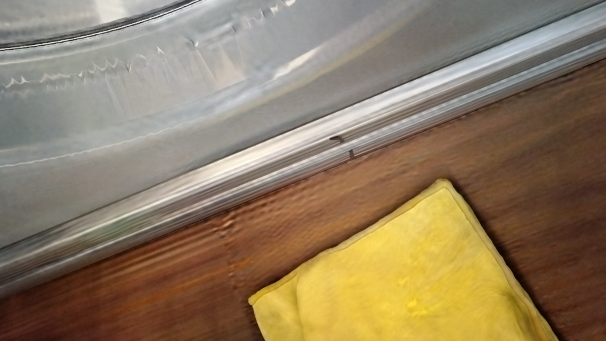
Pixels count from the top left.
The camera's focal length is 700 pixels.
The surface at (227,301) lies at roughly 313 millimetres from the camera.
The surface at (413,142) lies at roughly 314 millimetres from the camera.
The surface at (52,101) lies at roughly 240 millimetres from the camera.
